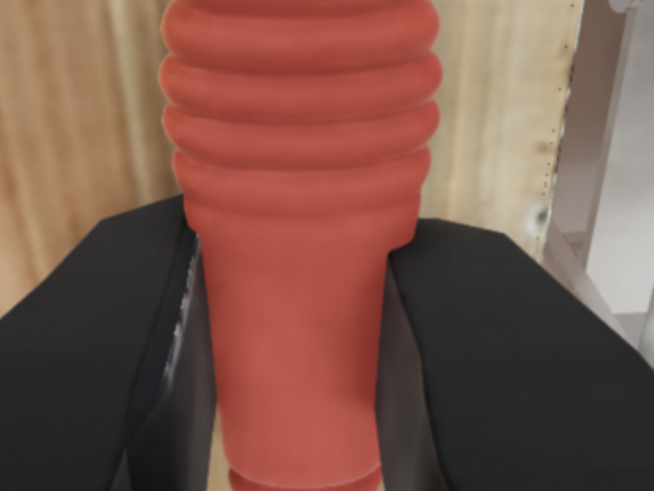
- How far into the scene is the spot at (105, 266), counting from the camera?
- 60 mm, roughly.
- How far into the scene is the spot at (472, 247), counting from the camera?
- 68 mm, roughly.
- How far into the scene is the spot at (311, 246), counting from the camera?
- 65 mm, roughly.
